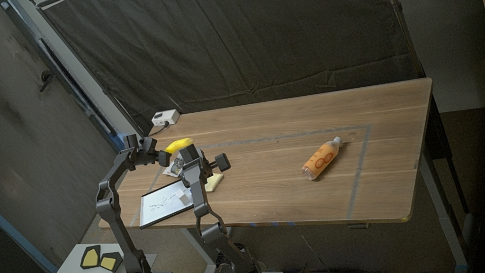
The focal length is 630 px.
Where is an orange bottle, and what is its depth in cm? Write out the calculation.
Position in the image: (330, 153)
Edges: (305, 176), (337, 140)
Size in the image = sqrt((337 - 305)^2 + (176 - 140)^2) = 48 px
Actual size: about 19.9 cm
Depth = focal length * actual size / size in the image = 630 * 19.9 / 48 = 261.2 cm
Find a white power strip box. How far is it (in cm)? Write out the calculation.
Position in the image: (160, 120)
Edges: (151, 120), (179, 116)
Size in the image = sqrt((179 - 151)^2 + (120 - 116)^2) = 28 px
Actual size: about 15.4 cm
Depth = focal length * actual size / size in the image = 630 * 15.4 / 28 = 346.5 cm
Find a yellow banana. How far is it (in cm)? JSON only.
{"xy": [183, 143], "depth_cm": 272.4}
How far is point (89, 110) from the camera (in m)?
4.554
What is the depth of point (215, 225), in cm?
196.1
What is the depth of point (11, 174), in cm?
395.8
